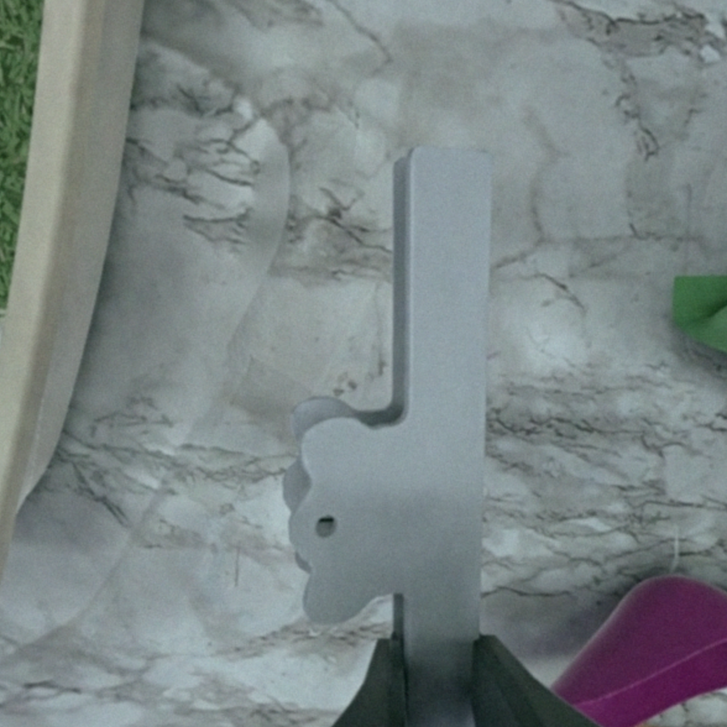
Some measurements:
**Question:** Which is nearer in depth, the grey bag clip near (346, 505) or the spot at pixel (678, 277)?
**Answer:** the grey bag clip near (346, 505)

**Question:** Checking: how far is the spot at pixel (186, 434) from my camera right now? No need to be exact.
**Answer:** 25 centimeters

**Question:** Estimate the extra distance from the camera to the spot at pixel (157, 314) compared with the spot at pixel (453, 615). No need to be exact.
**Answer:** 12 centimeters

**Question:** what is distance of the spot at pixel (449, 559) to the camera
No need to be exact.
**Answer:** 12 centimeters

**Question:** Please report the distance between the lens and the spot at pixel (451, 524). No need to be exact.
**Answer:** 12 centimeters

